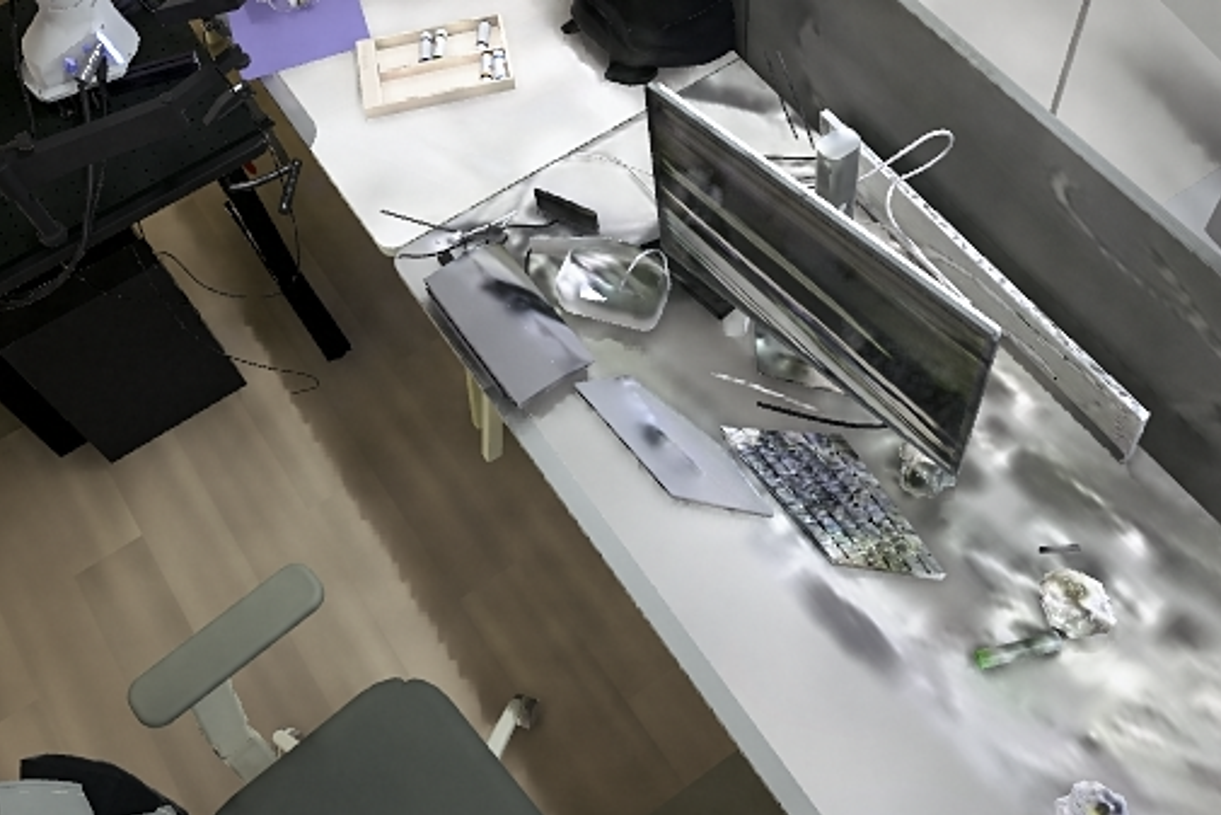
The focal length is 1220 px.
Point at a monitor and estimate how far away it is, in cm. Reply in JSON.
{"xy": [922, 371], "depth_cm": 159.3}
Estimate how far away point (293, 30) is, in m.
2.418
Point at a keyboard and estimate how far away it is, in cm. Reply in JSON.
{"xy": [818, 499], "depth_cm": 182.1}
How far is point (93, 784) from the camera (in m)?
1.643
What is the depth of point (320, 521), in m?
2.700
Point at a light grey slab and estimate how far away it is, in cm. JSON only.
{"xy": [668, 463], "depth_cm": 187.6}
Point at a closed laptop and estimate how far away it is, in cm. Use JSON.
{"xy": [516, 305], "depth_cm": 199.3}
